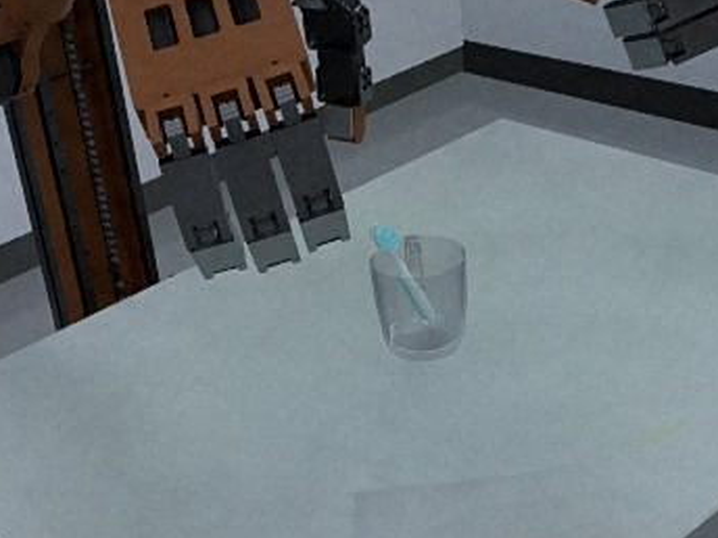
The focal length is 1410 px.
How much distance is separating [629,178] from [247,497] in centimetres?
61.4

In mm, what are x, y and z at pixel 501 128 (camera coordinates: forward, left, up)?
(1615, -162, 160)

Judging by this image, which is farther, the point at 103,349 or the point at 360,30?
the point at 103,349

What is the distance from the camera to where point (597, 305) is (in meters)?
1.234

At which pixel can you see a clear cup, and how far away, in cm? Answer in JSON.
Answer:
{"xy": [414, 313], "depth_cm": 114.7}

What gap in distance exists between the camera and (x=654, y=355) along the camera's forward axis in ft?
3.783

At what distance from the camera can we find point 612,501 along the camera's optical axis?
38.96 inches

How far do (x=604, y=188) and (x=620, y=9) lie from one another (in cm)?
25.8

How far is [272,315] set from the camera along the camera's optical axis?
4.193 feet

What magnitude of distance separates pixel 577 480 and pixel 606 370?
0.151 metres

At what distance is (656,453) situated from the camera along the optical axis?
3.394 feet

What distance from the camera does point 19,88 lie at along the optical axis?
1.241m

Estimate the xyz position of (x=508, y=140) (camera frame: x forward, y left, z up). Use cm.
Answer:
(158.0, -16.6, 14.3)

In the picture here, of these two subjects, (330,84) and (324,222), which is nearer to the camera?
(324,222)

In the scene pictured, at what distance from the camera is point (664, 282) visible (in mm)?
1258

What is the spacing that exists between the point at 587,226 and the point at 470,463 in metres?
0.400

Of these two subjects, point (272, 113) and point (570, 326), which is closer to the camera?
point (272, 113)

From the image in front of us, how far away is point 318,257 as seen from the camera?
1373 mm
